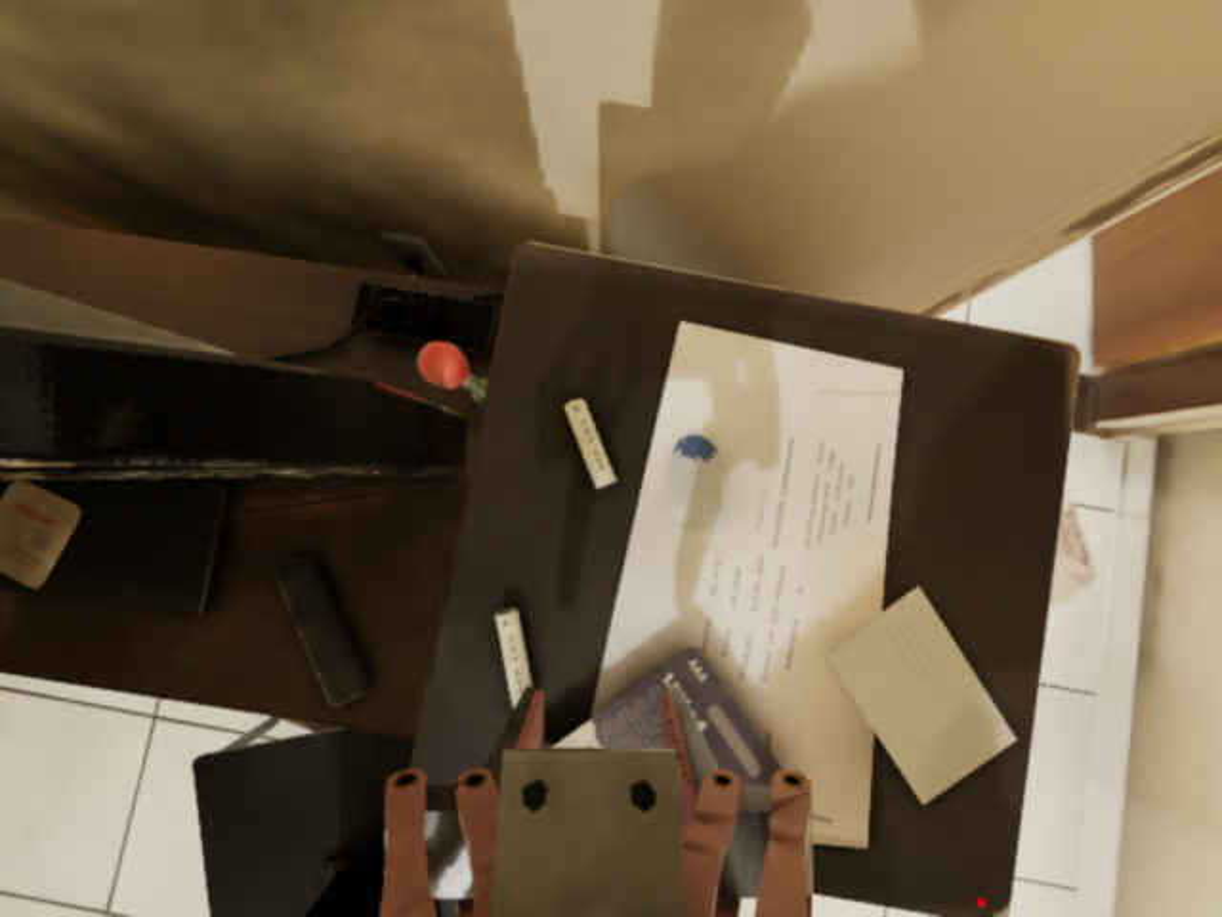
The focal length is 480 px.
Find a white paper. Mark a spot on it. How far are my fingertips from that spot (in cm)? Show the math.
Where the fingertips would meet: at (602, 710), depth ≈ 19.4 cm
White paper: at (793, 524), depth ≈ 23.4 cm
Ahead = object depth - fingertip depth = 23.4 - 19.4 = 4.0 cm
Right of the fingertips ≈ 9.1 cm
Down from the fingertips ≈ -6.9 cm
Straight-line distance = √(ahead² + right² + down²) = √(4.0² + 9.1² + (-6.9)²) = 12.1 cm
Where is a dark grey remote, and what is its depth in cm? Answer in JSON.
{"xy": [340, 652], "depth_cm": 44.0}
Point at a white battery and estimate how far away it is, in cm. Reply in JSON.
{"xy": [508, 619], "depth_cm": 22.2}
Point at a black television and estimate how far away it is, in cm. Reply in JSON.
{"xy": [77, 404], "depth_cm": 11.5}
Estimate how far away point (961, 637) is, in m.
0.231
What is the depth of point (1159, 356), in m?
1.028
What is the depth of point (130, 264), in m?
0.484
